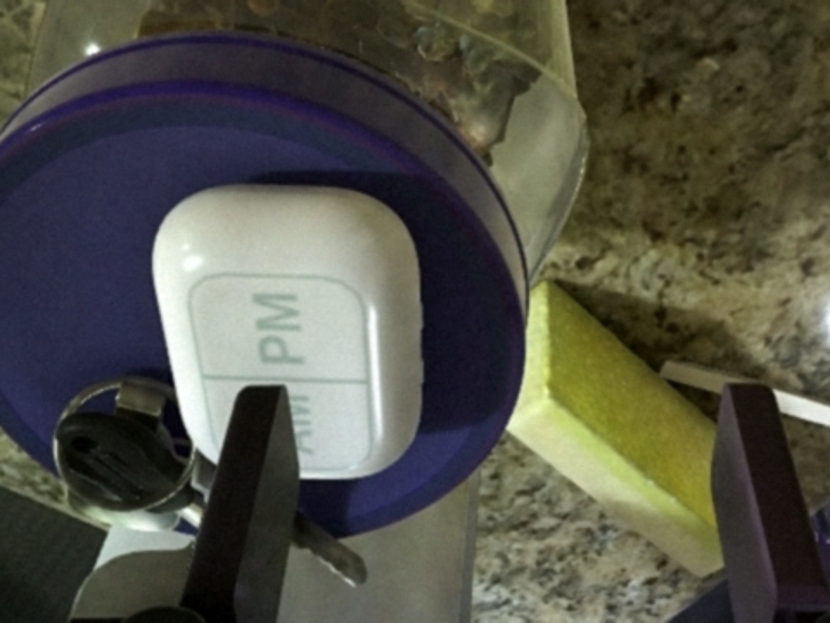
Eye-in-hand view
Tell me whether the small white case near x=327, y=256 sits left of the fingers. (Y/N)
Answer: Y
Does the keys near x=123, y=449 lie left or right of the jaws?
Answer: Left
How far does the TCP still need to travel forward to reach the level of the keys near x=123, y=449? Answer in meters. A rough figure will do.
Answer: 0.03 m
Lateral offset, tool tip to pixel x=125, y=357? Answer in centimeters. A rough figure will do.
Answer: Left 8 cm
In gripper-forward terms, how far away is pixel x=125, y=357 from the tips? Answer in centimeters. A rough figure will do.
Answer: 4 cm
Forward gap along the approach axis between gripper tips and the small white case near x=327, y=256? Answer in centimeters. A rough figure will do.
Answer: 2 cm
